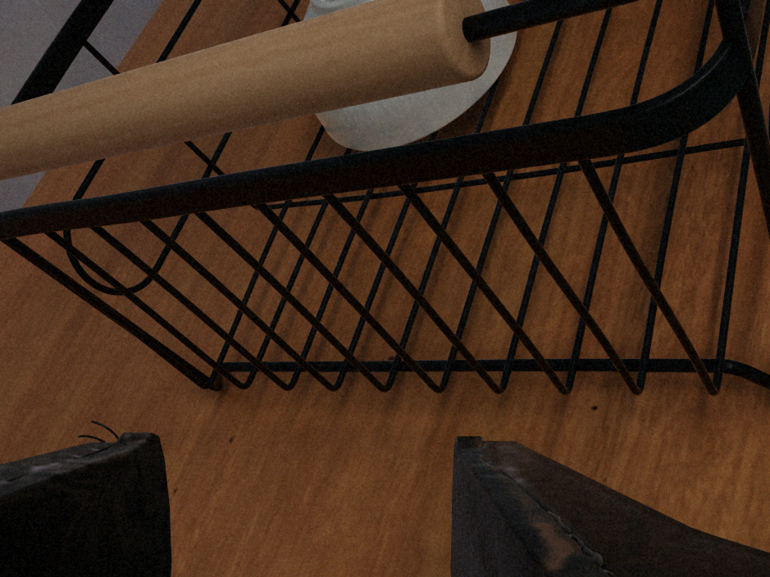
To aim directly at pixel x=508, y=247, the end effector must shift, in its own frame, down.
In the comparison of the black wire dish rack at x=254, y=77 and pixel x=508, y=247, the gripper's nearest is the black wire dish rack at x=254, y=77.
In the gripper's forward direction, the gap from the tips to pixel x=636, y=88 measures 0.335 m.
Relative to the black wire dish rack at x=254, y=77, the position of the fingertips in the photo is lower.
